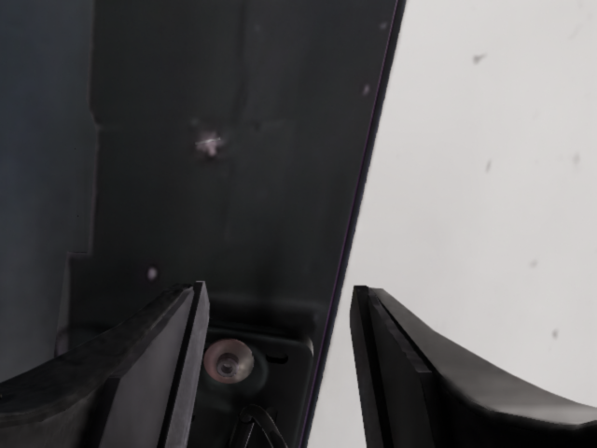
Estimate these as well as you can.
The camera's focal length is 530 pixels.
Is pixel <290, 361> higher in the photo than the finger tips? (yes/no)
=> No.
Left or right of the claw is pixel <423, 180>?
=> Pixel <423, 180>? right.
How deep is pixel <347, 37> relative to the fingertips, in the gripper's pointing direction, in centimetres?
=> 13.4 cm along the approach axis.
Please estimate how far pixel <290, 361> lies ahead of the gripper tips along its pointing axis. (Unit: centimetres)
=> 3.4 cm forward.
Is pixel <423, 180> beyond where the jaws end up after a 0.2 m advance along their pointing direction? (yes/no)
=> No
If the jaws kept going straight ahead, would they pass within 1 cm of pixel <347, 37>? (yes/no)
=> No
